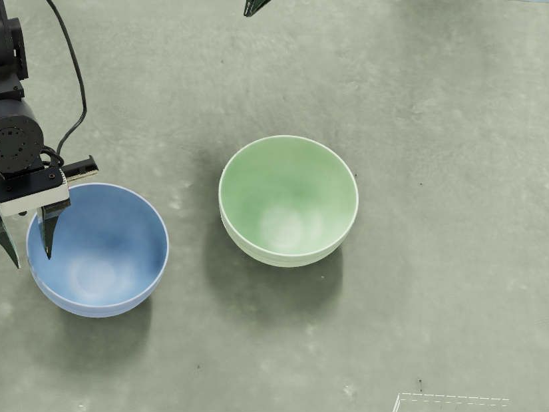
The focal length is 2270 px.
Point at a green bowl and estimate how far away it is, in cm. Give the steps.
Location: (290, 198)
Endpoints: (218, 201), (358, 201)
Apparent size = 358 − 218 = 140 px
True size ≈ 14.6 cm
Distance = focal length × true size ÷ apparent size = 2270 × 14.6 ÷ 140 = 236.7 cm
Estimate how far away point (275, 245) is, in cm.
241.3
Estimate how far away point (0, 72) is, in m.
2.179
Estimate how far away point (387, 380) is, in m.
2.353
